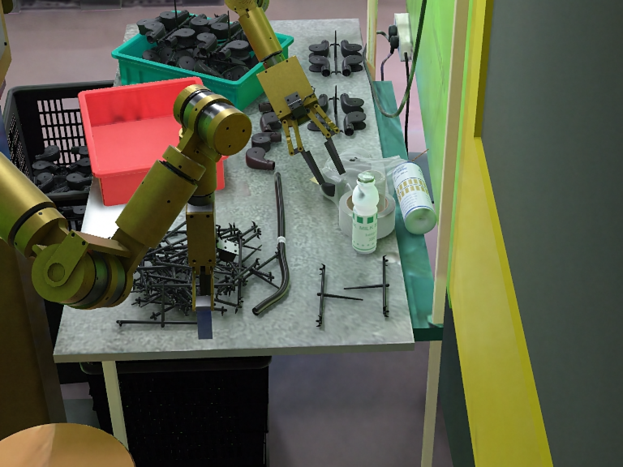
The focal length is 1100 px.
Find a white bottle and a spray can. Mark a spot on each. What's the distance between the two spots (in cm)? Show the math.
White bottle: at (365, 237), depth ≈ 199.4 cm
Spray can: at (410, 183), depth ≈ 213.3 cm
Gap in the image plane ≈ 14.1 cm
Depth gap = 213.3 − 199.4 = 13.9 cm
Total distance = √(gap in the image plane² + depth gap²) = √(14.1² + 13.9²) = 19.8 cm
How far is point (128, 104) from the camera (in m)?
2.388
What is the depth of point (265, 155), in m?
2.302
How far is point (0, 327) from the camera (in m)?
2.228
